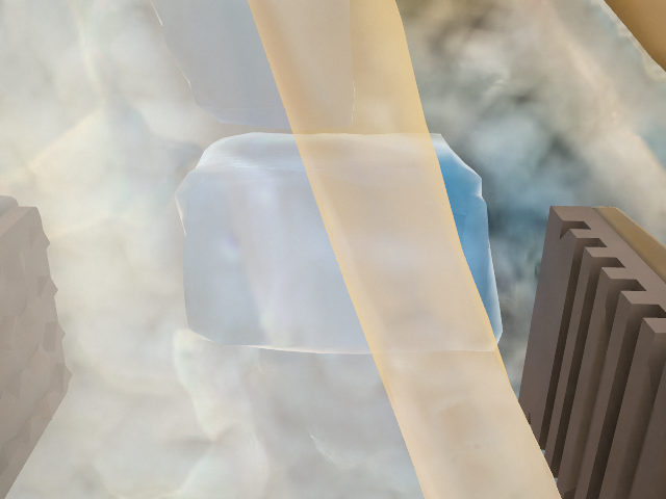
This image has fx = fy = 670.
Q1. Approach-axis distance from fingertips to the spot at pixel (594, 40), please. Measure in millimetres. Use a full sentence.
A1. Ignoring sideways offset, the spot at pixel (594, 40) is ahead of the fingertips along the gripper's pointing direction by 29 millimetres.

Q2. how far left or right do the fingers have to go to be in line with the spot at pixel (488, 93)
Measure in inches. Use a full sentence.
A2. Measured left/right from the fingertips, the spot at pixel (488, 93) sits 0.9 inches to the right.

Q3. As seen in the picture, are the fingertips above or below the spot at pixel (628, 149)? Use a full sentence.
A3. The fingertips appear below the spot at pixel (628, 149) in the picture.

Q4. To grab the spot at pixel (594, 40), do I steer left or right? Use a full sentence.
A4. Relative to the gripper, the spot at pixel (594, 40) is on the right.

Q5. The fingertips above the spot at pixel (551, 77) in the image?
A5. No.

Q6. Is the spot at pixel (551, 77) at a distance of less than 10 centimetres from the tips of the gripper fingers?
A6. Yes.

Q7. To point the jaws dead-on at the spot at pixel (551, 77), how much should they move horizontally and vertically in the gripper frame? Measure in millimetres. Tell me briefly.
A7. It's 31 millimetres to the right and 20 millimetres up.

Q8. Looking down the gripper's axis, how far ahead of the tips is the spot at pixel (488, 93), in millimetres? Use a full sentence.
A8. The approach depth from the fingertips to the spot at pixel (488, 93) is about 24 millimetres.

